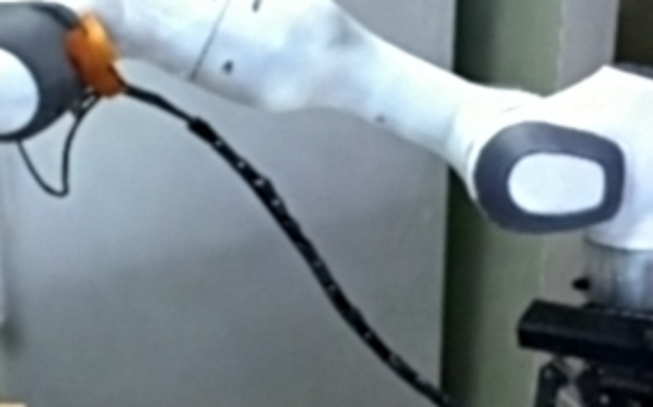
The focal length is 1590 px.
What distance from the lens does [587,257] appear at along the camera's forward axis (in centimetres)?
120.9

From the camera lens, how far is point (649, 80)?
115.9cm

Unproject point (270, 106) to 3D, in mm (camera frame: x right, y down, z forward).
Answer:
(-41, -71, 1168)

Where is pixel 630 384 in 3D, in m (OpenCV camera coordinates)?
(0.236, 0.141, 1.230)

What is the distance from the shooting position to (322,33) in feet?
3.787

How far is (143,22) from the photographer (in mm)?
1133

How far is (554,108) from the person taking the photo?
117.2 centimetres

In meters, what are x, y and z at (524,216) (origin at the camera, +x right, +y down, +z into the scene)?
(0.145, 0.009, 1.157)

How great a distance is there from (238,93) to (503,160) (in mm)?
199

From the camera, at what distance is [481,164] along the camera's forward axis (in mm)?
1166

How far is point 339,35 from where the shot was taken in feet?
3.866

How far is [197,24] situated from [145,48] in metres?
0.048

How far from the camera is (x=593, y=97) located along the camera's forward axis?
3.836 feet

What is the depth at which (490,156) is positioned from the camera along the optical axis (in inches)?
45.76

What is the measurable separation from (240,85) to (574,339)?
0.304 meters
